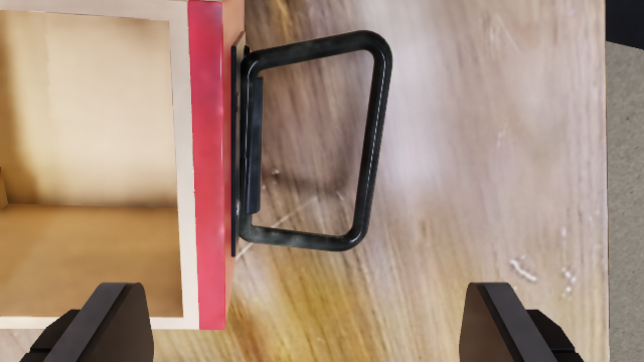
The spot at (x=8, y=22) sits 209 mm from the camera.
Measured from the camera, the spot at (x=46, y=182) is 239 mm away.
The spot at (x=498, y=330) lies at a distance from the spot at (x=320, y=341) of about 233 mm.
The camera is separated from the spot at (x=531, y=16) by 225 mm.
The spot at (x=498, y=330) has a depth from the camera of 80 mm.
